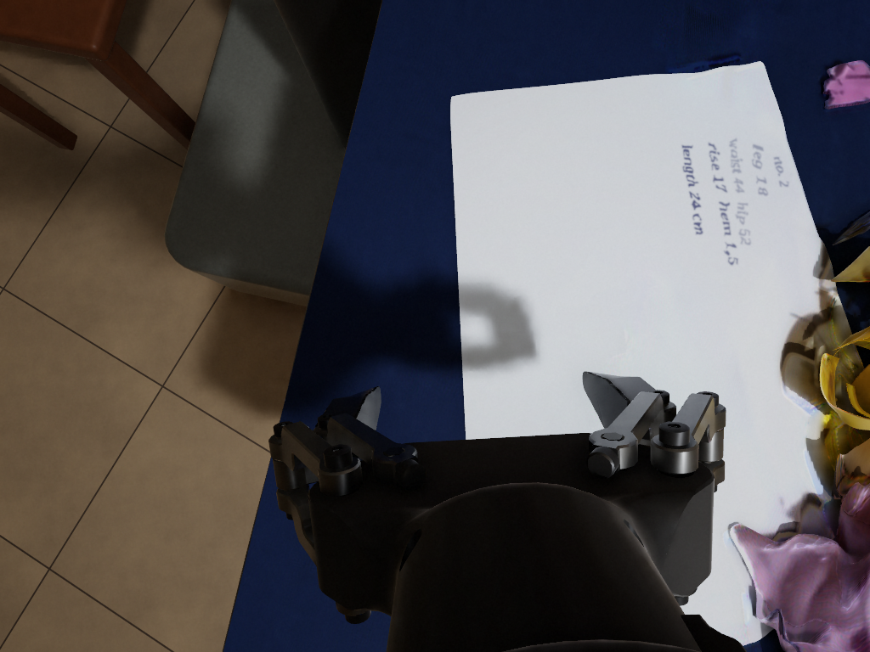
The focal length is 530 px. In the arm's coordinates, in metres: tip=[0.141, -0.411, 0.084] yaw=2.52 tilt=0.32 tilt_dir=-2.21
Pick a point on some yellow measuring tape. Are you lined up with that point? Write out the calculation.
Yellow measuring tape: at (830, 362)
Going straight down, the gripper lands at: (477, 383)
Gap right in the picture ~ 0.167 m
Gap up in the picture ~ -0.003 m
Picture right, in the arm's axes = (cos(yaw), sin(yaw)) = (cos(2.52), sin(2.52)) = (-0.813, 0.582)
Picture up, in the arm's axes = (-sin(yaw), cos(yaw)) = (-0.582, -0.813)
Move = gap right * picture right + gap up * picture up = 0.167 * (-0.813, 0.582) + (-0.003) * (-0.582, -0.813) = (-0.134, 0.100) m
Target = tip + move = (0.141, -0.411) + (-0.134, 0.100) = (0.007, -0.311) m
Length of the move = sqrt((-0.134)**2 + 0.100**2) = 0.167 m
Lined up (within 0.02 m)? 0.167 >= 0.02, so no
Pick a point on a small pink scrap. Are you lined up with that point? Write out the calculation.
Small pink scrap: at (853, 78)
Going straight down, the gripper lands at: (477, 383)
Gap right in the picture ~ 0.213 m
Gap up in the picture ~ 0.145 m
Picture right, in the arm's axes = (cos(yaw), sin(yaw)) = (cos(2.52), sin(2.52)) = (-0.813, 0.582)
Picture up, in the arm's axes = (-sin(yaw), cos(yaw)) = (-0.582, -0.813)
Move = gap right * picture right + gap up * picture up = 0.213 * (-0.813, 0.582) + 0.145 * (-0.582, -0.813) = (-0.258, 0.006) m
Target = tip + move = (0.141, -0.411) + (-0.258, 0.006) = (-0.117, -0.405) m
Length of the move = sqrt((-0.258)**2 + 0.006**2) = 0.258 m
Lined up (within 0.02 m)? 0.258 >= 0.02, so no
